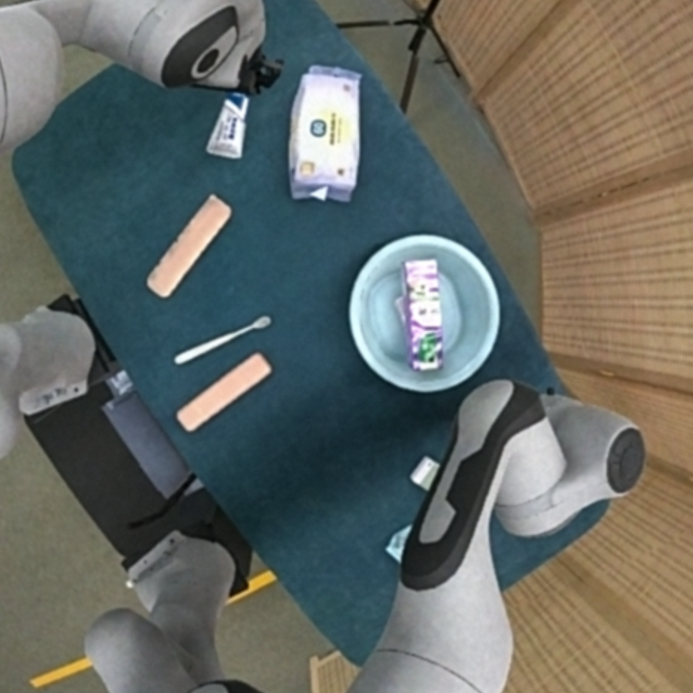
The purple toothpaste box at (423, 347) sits 79.5 centimetres from the camera.
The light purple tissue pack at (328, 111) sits 75.2 centimetres from the camera.
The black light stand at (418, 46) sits 135.3 centimetres from the camera.
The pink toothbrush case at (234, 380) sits 82.7 centimetres from the camera.
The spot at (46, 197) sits 77.7 centimetres from the camera.
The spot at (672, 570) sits 98.8 centimetres from the camera.
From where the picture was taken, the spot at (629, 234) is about 110.7 centimetres away.
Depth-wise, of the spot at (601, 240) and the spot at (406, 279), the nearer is the spot at (406, 279).
